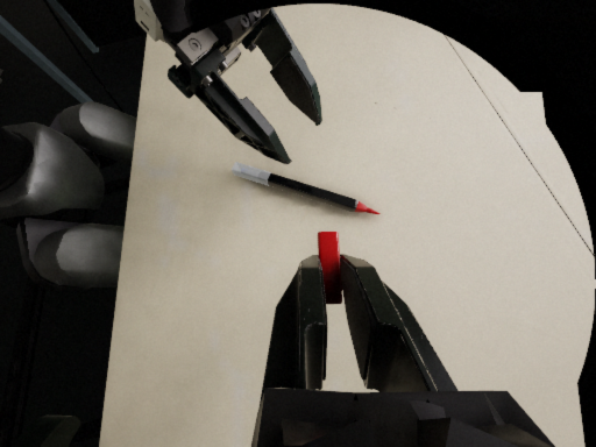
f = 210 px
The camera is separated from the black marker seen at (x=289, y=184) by 19.8 cm.
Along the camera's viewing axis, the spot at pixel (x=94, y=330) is 92.3 cm out.
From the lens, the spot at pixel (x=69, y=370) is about 87.4 cm away.
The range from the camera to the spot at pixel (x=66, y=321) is 94.0 cm.
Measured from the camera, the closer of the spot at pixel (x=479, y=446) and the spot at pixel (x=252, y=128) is the spot at pixel (x=479, y=446).
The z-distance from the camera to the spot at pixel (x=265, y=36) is 14.8 cm.
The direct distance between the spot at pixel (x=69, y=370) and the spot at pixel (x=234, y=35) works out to 138.8 cm.
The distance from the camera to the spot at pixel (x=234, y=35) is 10.8 cm.
